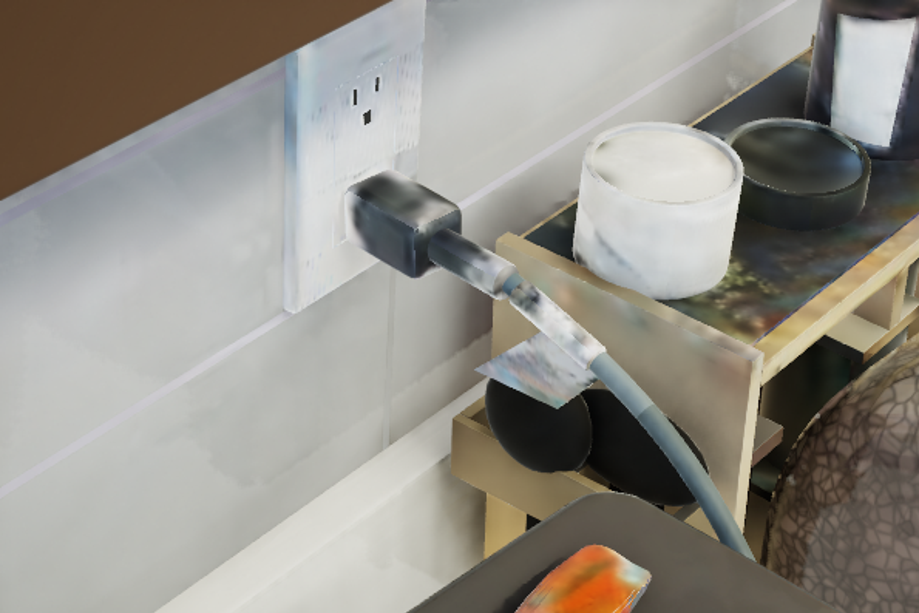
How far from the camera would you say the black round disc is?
1.014 m
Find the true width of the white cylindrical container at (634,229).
0.063 m
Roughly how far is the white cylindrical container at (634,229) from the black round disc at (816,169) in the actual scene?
0.119 m
